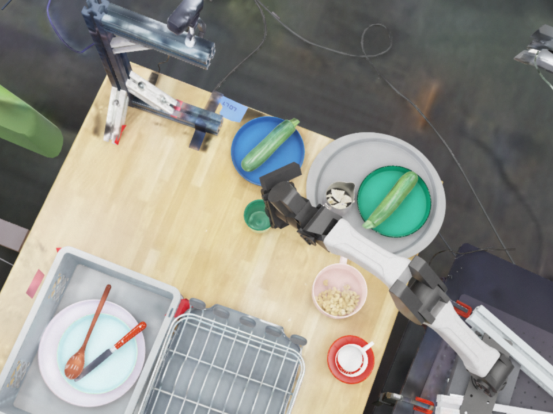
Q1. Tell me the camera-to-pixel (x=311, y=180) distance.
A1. ~1.92 m

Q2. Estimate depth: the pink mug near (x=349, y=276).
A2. ~1.87 m

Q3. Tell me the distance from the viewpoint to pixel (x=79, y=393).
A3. ~1.79 m

